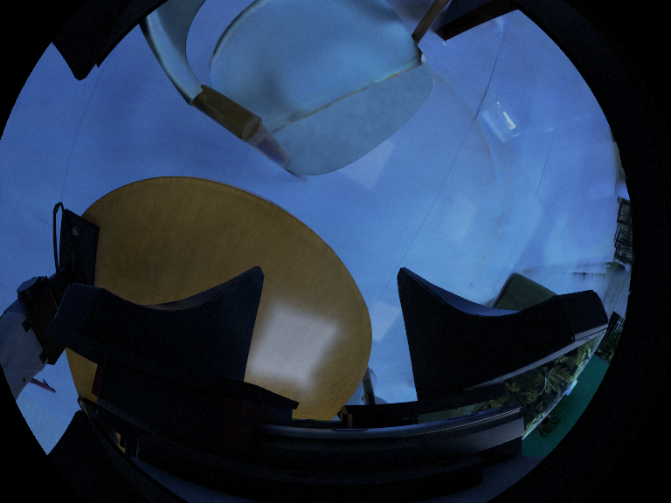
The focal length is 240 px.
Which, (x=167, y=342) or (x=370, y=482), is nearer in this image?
(x=370, y=482)

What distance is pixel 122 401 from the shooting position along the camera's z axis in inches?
0.91

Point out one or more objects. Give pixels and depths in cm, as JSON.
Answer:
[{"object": "armchair", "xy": [273, 67], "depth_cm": 35.3}]

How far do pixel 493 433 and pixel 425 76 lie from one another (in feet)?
2.017

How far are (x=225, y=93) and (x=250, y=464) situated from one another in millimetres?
498

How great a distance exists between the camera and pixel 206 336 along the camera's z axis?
81 mm

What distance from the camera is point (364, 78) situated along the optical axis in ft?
1.309

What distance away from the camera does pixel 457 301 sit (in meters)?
0.086

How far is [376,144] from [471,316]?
1.543 ft

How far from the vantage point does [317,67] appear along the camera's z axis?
0.372 m

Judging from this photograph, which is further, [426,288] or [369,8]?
[369,8]

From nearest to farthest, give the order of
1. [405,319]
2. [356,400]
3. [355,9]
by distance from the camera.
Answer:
[405,319] → [355,9] → [356,400]

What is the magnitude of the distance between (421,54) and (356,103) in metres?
0.229

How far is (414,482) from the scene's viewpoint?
0.018 metres

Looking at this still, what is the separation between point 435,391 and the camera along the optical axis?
87 mm

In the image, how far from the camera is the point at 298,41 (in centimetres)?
34.2

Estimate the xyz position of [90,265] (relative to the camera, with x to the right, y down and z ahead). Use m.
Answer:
(-0.334, 0.020, 0.211)

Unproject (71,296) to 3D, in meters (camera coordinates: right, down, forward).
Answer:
(-0.064, 0.011, 0.033)
